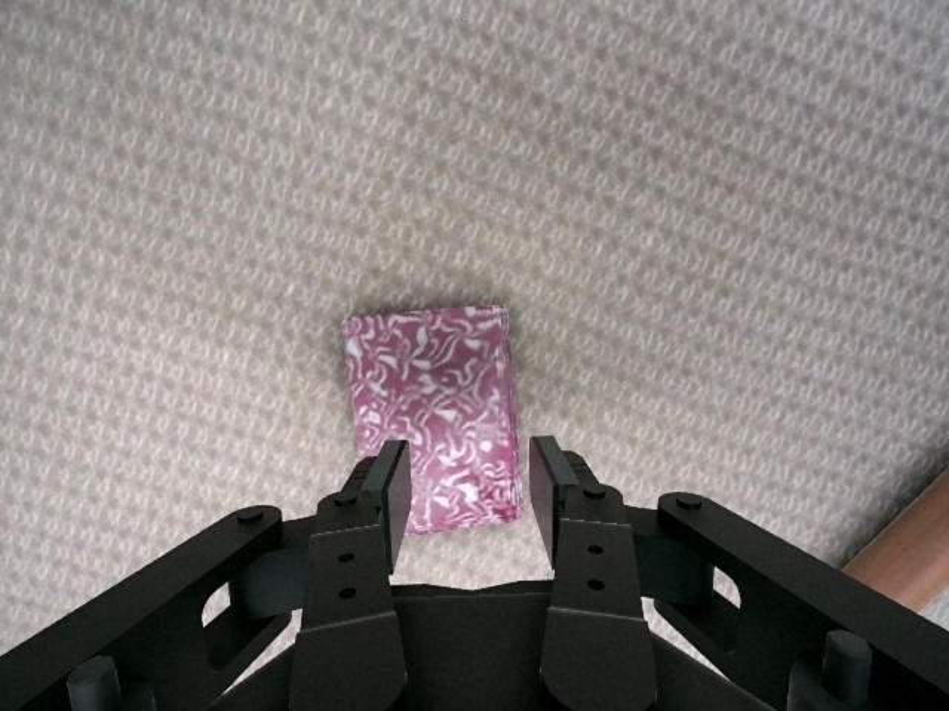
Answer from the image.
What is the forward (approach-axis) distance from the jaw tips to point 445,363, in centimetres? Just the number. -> 4.2
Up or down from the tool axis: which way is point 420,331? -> up
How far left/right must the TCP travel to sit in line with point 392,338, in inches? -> 1.1 left
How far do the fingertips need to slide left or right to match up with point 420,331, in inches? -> 0.7 left
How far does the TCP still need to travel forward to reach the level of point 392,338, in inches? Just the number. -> 1.6
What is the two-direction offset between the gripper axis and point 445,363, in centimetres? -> 0.9 left and 2.6 up
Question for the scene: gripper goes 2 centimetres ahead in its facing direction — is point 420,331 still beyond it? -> Yes.
